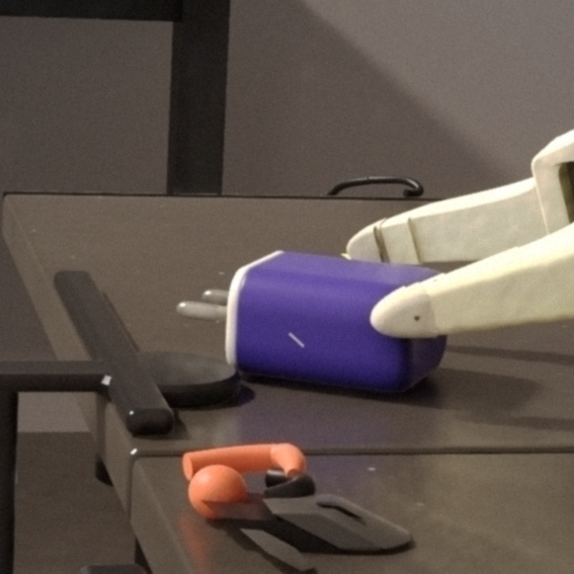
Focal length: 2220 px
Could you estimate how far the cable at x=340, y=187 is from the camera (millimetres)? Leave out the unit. 929
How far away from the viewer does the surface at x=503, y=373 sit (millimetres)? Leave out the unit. 603
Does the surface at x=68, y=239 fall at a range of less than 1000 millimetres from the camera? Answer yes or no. Yes.
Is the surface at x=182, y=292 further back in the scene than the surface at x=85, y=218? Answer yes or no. No.
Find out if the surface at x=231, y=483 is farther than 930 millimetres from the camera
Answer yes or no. No.
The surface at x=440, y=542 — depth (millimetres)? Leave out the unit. 454
